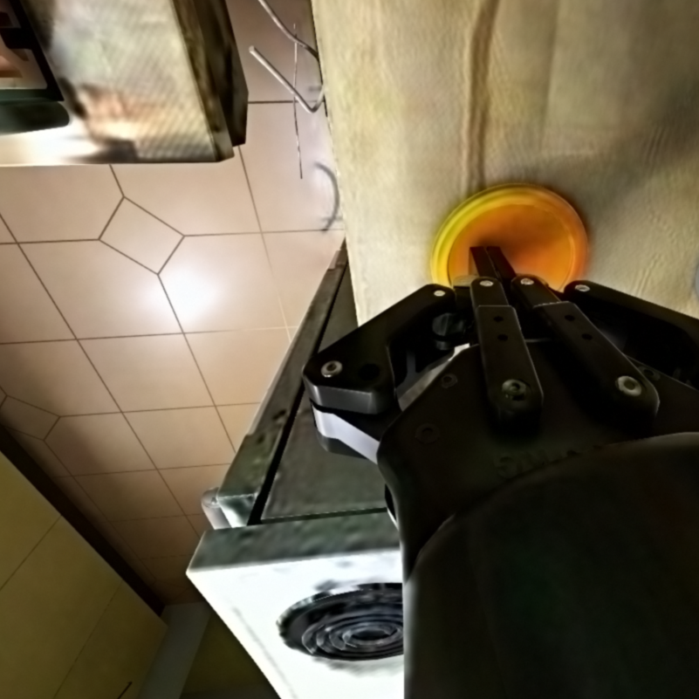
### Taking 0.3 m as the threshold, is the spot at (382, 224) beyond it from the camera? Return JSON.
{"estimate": false}

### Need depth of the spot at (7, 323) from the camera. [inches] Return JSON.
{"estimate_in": 59.0}

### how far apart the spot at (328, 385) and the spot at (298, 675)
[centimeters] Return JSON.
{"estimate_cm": 60.5}

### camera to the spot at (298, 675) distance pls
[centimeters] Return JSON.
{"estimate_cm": 56.0}

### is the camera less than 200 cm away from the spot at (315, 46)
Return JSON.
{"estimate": true}

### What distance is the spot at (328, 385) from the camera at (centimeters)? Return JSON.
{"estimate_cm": 8.9}

